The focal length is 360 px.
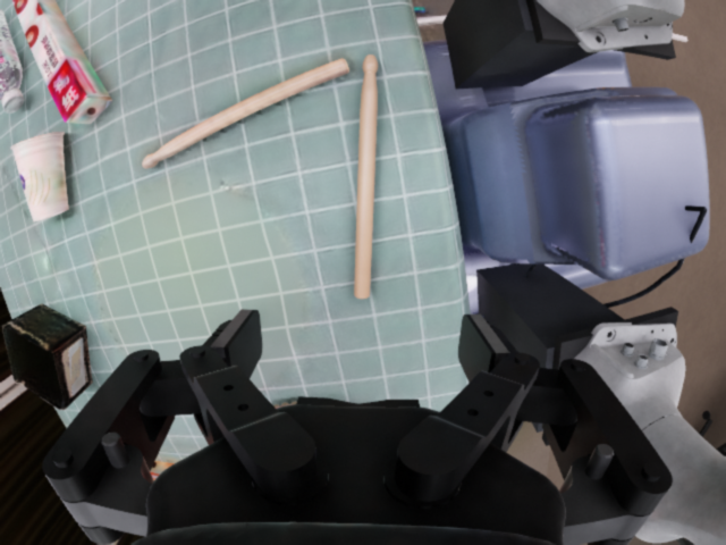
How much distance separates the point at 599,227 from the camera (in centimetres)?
32.2

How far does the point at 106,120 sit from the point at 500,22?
1.565ft

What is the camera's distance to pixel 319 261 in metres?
0.356

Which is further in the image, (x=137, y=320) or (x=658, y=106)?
(x=137, y=320)

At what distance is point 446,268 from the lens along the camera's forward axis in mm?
355

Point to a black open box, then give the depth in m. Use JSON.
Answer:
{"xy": [51, 358], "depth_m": 0.412}

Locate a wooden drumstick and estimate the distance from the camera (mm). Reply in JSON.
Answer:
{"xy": [369, 170], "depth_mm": 313}

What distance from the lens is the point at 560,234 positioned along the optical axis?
0.415 meters

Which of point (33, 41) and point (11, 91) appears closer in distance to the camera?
point (33, 41)

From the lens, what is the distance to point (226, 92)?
306 mm

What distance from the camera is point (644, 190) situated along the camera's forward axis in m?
0.292

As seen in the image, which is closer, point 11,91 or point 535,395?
point 535,395

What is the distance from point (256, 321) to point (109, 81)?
382 mm

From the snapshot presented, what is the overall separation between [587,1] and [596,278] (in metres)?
0.646

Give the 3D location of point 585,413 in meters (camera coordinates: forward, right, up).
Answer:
(0.075, 0.058, -0.037)

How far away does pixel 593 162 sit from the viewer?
0.302 m

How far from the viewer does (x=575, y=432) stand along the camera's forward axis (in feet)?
0.258

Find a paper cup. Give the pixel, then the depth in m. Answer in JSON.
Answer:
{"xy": [47, 167], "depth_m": 0.282}

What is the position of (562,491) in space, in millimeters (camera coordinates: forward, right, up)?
(65, 48, -53)

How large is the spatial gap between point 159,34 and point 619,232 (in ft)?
1.778
